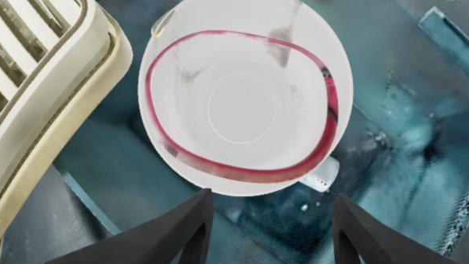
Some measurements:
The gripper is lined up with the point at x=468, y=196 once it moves 12.7 cm right and 3.0 cm down.
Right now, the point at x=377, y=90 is 15.6 cm from the gripper tips.
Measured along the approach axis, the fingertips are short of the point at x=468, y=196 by 3.2 cm.
